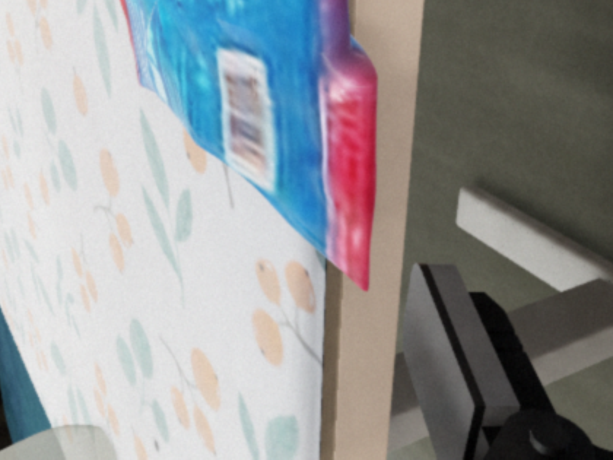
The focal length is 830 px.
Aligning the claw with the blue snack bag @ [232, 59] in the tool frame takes 1.1 cm to the right and 1.2 cm up.
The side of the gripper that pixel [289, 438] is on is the right.
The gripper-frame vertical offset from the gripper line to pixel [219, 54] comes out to 1.1 cm up.
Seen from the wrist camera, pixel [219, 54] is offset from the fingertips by 0.8 cm to the right.
